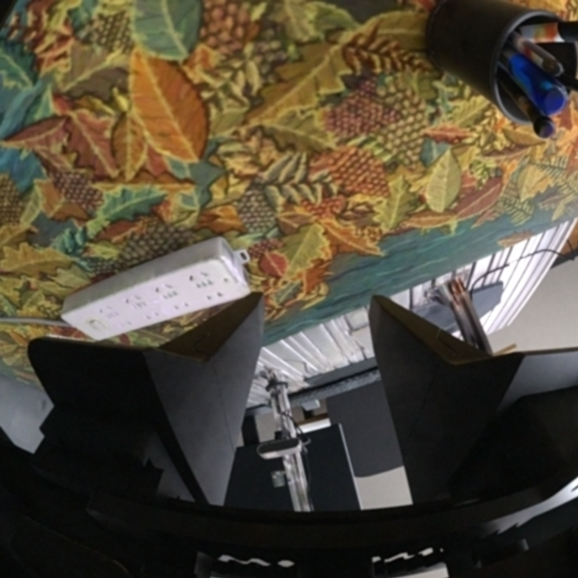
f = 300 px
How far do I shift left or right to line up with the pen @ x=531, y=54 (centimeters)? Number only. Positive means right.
9.7
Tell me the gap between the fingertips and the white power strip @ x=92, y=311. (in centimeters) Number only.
30.3
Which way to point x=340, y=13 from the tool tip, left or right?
right
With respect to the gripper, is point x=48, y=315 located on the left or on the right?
left
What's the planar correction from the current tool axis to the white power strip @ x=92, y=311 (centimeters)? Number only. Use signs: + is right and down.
[-24.9, 9.0]
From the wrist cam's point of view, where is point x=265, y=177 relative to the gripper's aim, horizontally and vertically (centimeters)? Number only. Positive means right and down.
[-3.8, -3.5]
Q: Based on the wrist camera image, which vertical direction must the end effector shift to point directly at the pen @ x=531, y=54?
up
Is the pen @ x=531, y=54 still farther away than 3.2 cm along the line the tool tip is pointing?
No.
